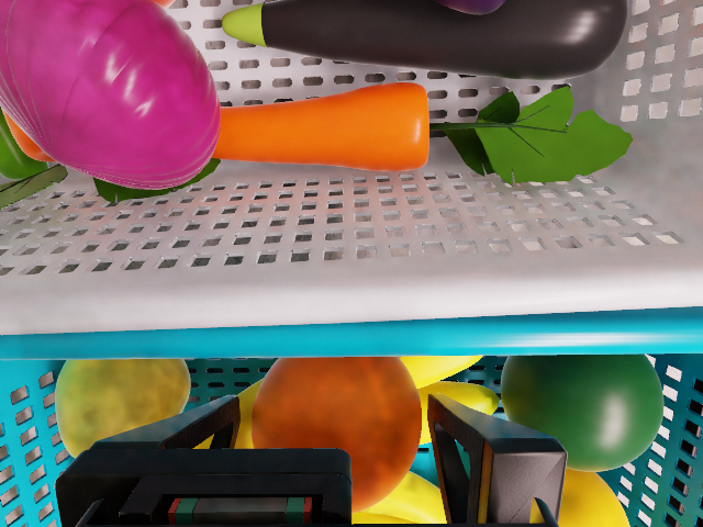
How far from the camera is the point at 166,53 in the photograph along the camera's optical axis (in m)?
0.124

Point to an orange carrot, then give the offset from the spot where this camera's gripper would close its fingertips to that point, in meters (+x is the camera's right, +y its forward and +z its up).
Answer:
(246, 133), offset (-0.037, -0.004, 0.116)

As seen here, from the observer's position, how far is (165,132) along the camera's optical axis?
0.131 metres

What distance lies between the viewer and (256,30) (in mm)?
181

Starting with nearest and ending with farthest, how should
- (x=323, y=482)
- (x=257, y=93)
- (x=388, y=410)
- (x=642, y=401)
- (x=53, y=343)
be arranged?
(x=323, y=482) → (x=53, y=343) → (x=388, y=410) → (x=642, y=401) → (x=257, y=93)

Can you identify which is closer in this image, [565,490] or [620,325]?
[620,325]

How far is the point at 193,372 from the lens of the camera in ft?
0.808

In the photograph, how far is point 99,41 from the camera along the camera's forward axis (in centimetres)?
11.4

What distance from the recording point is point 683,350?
0.126 m

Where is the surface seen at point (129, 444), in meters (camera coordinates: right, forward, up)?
(-0.058, 0.116, -0.047)

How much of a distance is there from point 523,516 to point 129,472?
0.322ft

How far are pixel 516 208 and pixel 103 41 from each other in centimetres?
13.8

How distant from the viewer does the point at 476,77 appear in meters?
0.202

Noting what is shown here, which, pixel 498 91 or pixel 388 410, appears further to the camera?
pixel 498 91

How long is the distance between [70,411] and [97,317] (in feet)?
0.294

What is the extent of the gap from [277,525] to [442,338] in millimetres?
62

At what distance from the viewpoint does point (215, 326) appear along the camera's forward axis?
0.408 feet

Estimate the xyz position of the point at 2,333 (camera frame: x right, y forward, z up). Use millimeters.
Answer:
(-98, 123, -20)
